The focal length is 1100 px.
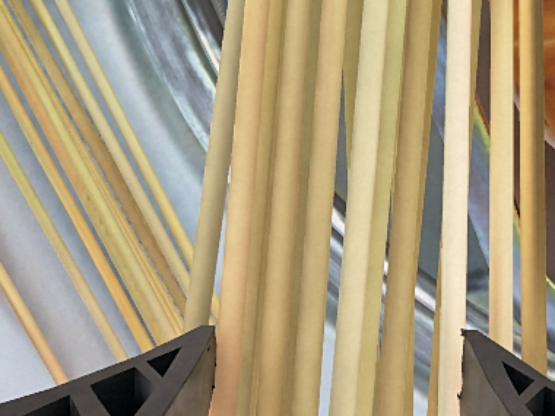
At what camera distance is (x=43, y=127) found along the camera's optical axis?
0.890 feet

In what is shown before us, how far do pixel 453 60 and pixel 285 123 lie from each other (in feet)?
0.071

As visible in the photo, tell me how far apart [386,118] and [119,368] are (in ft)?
0.141

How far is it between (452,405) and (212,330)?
0.090 feet

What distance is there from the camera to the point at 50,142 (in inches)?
10.67

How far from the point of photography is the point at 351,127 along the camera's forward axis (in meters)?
0.134

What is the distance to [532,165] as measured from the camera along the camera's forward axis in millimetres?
123

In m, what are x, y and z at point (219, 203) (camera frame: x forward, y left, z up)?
(0.131, 0.007, 0.001)

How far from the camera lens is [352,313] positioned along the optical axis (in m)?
0.117

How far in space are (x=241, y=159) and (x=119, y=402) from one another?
33mm

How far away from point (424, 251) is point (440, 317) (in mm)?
222

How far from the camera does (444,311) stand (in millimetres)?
123

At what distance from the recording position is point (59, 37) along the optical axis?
277 millimetres

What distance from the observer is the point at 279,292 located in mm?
121

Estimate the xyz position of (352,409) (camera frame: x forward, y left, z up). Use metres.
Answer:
(0.115, -0.008, -0.021)

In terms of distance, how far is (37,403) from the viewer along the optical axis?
0.092 metres

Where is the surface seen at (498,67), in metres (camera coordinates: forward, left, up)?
(0.134, -0.027, 0.017)

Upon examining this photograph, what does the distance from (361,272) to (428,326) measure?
14.8 cm
